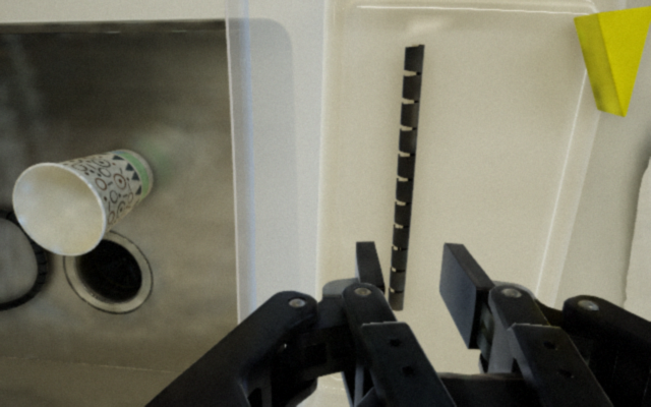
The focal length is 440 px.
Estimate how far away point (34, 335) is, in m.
0.59
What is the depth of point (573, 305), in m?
0.12
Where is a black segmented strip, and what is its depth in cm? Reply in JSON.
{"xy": [404, 166], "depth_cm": 26.2}
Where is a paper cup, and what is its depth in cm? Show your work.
Position in the image: (63, 223)
Edge pixels: (77, 158), (93, 249)
Size in pixels = sqrt((93 - 77)**2 + (249 - 158)**2) = 92 px
Real size ~ 8.4 cm
Depth = focal length * real size / size in pixels = 440 * 8.4 / 92 = 40.2 cm
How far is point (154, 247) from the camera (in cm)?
52.4
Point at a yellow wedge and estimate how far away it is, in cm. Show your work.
Position in the image: (609, 51)
Edge pixels: (611, 11), (625, 116)
Size in pixels = sqrt((625 - 611)**2 + (116 - 11)**2) = 106 px
Real size ~ 5.1 cm
Depth = focal length * real size / size in pixels = 440 * 5.1 / 106 = 21.2 cm
